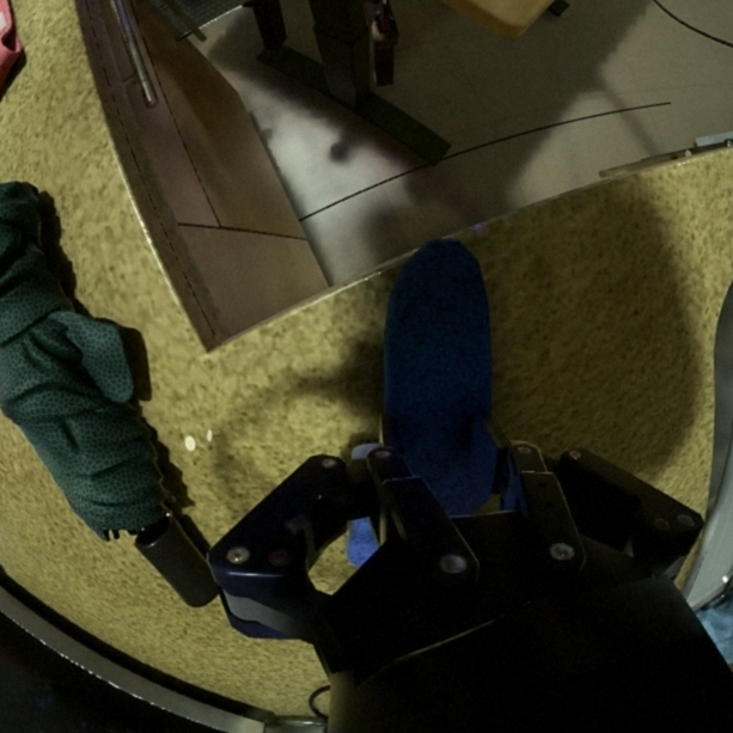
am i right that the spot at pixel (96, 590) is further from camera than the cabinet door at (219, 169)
no
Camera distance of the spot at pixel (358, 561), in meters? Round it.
roughly 0.20 meters
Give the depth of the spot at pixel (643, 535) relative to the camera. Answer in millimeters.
roughly 76 millimeters
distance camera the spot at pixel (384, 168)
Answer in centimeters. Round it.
roughly 92 centimeters
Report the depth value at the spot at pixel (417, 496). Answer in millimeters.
roughly 94 millimeters
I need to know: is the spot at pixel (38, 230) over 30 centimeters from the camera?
no
